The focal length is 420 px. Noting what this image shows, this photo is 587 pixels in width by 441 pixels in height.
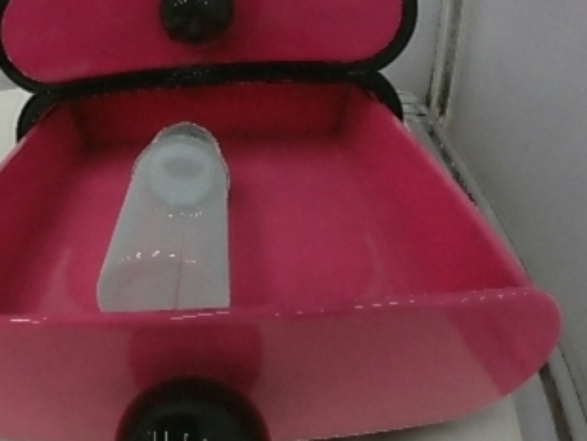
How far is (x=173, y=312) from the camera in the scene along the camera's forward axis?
0.222 feet

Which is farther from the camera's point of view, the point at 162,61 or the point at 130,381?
the point at 162,61

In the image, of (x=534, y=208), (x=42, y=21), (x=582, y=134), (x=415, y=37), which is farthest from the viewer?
(x=415, y=37)

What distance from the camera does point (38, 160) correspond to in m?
0.17

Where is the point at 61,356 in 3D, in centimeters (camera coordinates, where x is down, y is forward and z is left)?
(2.5, 6.8, 4.4)

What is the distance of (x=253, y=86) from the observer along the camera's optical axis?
225 mm

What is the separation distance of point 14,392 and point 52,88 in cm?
14.7

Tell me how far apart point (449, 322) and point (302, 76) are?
141 mm

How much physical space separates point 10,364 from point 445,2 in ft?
1.48

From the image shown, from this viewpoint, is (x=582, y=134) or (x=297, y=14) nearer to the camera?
(x=297, y=14)

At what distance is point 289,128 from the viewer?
0.24 meters

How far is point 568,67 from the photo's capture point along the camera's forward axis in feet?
0.73

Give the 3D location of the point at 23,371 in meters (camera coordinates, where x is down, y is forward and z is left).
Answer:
(0.030, 0.070, 0.055)

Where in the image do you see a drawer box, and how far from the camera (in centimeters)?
(276, 44), 17.6 centimeters

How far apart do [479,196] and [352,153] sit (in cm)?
10.8

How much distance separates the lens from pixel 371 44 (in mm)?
181

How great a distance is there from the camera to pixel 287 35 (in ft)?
0.57

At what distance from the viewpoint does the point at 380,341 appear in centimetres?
7.7
